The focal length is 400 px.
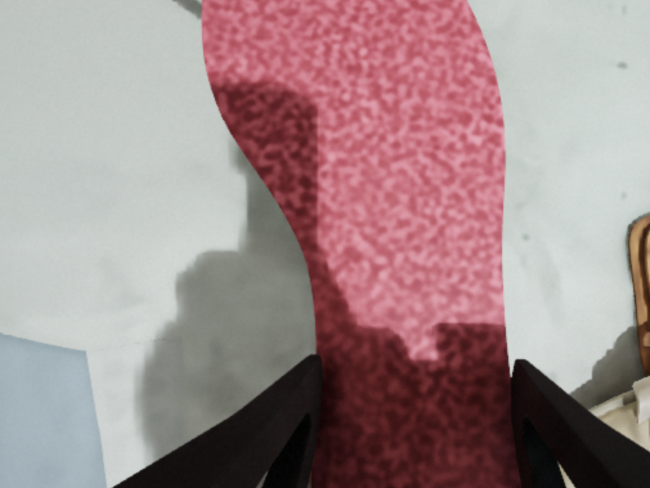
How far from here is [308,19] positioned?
0.445 ft

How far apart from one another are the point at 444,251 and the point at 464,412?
0.045 meters

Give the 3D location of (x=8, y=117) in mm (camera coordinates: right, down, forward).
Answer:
(-151, -62, 264)

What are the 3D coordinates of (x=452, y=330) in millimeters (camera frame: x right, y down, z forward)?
(38, 25, 104)

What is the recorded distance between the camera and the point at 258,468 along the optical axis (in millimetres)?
69

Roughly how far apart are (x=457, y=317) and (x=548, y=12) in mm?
216

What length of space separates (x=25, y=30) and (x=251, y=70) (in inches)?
7.64

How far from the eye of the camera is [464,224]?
0.110 meters

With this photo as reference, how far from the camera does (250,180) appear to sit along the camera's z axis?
0.771ft

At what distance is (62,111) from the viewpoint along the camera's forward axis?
0.852 feet

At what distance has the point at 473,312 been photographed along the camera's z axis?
0.104 meters

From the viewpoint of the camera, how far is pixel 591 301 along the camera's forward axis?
0.187m

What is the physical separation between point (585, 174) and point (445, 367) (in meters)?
0.169

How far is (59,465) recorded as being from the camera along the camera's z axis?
0.233 metres

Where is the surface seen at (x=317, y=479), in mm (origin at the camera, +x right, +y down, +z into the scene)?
(1, 62, 102)

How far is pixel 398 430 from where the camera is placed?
0.101 meters
